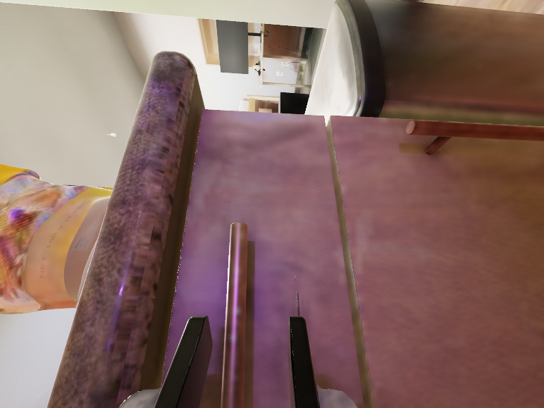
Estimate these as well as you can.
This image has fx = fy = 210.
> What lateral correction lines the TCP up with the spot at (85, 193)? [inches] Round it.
That's 6 inches left.
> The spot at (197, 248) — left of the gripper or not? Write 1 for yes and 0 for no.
1
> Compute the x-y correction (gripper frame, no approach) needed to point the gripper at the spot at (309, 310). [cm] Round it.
The gripper should go 4 centimetres right and 3 centimetres down.
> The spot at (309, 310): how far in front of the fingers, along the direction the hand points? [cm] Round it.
Looks like 4 centimetres.
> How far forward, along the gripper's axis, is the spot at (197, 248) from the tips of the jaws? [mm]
About 65 millimetres.
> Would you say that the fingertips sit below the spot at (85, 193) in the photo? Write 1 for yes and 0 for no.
1.
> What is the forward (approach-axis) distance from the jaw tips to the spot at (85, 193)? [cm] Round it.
Looks like 12 centimetres.
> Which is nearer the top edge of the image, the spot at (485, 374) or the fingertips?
The fingertips are nearer the top of the image than the spot at (485, 374).
